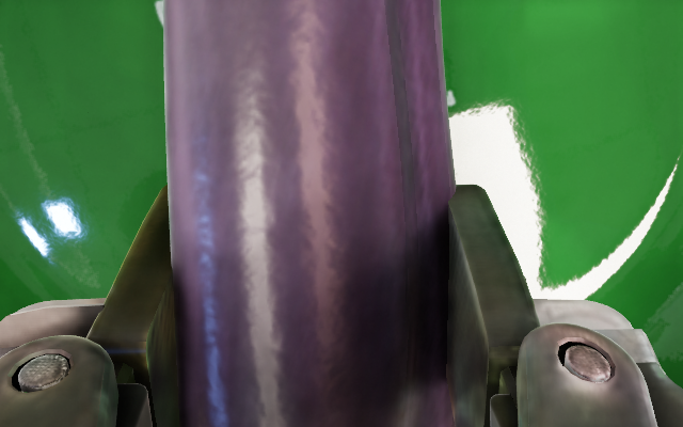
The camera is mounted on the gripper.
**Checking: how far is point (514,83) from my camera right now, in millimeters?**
132

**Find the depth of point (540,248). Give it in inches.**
5.6

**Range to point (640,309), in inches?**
5.6

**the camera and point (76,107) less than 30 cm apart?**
Yes

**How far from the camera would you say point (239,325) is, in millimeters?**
76

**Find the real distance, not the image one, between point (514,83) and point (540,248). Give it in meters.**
0.035

